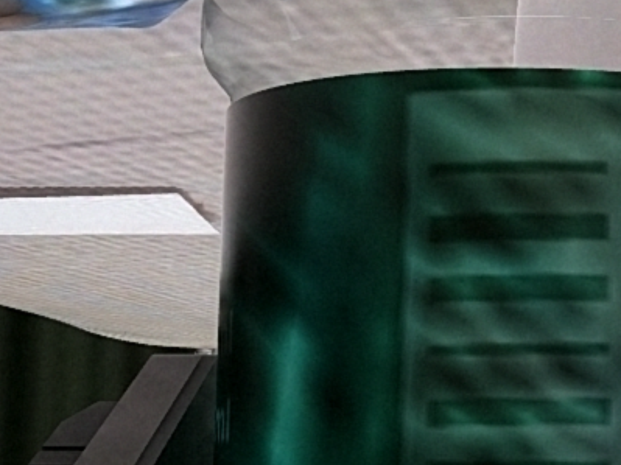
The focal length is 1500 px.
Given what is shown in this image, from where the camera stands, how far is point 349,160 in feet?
0.401

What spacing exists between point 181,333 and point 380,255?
81.9 centimetres

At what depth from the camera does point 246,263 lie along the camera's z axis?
0.132 meters

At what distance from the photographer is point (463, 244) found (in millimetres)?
116

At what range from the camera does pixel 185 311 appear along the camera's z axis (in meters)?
0.833

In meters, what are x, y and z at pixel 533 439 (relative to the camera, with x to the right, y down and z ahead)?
(0.017, 0.016, 0.113)

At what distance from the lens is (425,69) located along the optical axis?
0.393 ft

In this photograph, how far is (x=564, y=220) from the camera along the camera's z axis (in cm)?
11.5

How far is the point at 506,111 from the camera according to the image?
0.117 meters

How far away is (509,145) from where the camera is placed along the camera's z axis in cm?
11.6

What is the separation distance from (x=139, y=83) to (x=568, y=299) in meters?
0.291

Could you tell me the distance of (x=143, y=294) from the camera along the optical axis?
77.0 centimetres

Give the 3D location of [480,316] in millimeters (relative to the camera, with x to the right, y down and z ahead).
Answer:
(13, 7, 115)

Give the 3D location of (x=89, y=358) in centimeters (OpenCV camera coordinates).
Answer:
(-17.6, 10.2, 126.4)
